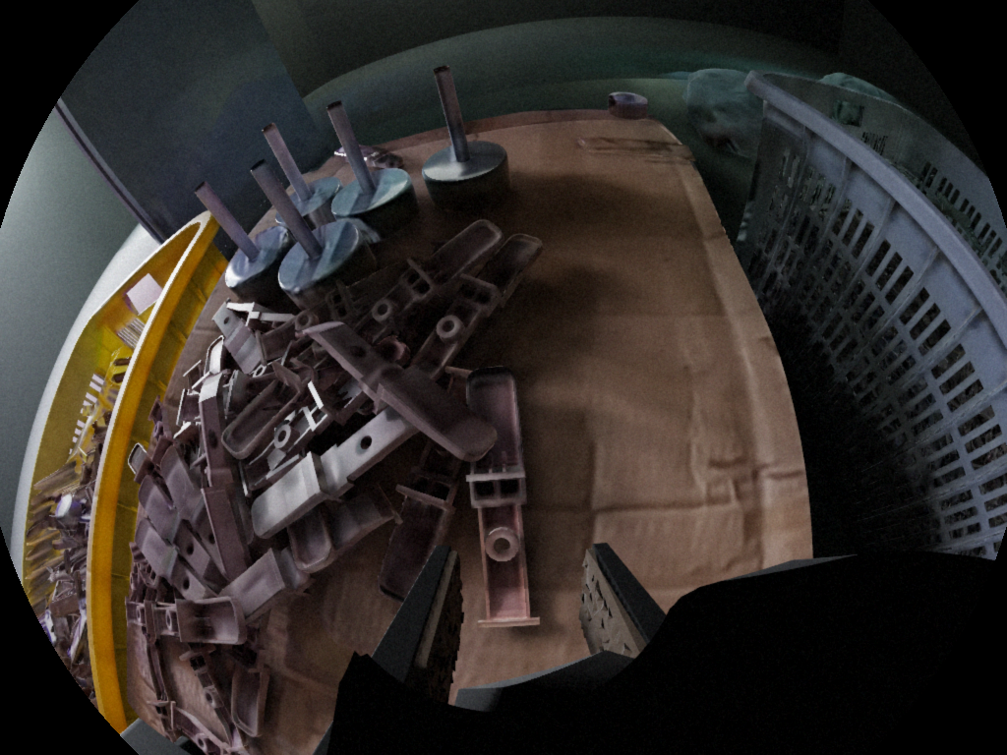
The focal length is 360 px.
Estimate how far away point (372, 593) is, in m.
0.123
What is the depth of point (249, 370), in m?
0.173
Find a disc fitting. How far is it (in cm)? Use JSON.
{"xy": [262, 261], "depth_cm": 19.9}
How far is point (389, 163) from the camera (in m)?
0.266
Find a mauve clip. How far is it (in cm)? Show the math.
Position in the image: (500, 517)
Edge pixels: (471, 498), (527, 494)
Apparent span = √((527 - 471)² + (498 - 494)²) = 56 px
Actual span ≈ 2.0 cm
Depth = focal length × actual span / apparent span = 360 × 2.0 / 56 = 12.9 cm
